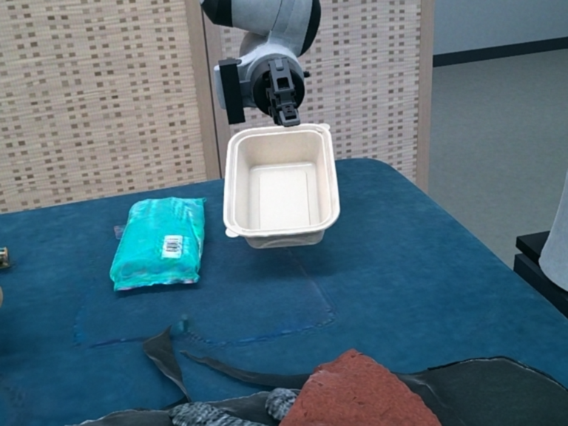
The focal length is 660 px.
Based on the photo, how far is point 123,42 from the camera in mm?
1247

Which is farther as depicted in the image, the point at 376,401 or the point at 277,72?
the point at 277,72

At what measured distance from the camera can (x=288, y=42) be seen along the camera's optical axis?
3.324 ft

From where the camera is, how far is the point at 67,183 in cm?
132.5

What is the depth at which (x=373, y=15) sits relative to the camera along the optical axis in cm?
136.6

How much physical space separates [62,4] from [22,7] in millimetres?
68

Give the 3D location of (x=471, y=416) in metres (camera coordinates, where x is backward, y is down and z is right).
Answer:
(-0.466, 0.142, 0.132)

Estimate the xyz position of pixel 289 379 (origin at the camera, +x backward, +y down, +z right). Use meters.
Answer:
(-0.560, 0.140, 0.005)

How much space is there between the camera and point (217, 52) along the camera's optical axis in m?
1.305

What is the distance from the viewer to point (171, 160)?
1.371 meters

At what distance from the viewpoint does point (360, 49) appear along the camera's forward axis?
1.390 m

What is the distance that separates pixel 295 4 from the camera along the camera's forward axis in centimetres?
98.1

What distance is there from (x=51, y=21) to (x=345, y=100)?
60.5cm

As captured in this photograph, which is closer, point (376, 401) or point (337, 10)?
point (376, 401)

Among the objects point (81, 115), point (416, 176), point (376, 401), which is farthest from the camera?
point (416, 176)

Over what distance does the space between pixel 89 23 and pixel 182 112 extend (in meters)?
0.242

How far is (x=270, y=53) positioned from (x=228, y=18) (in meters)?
0.089
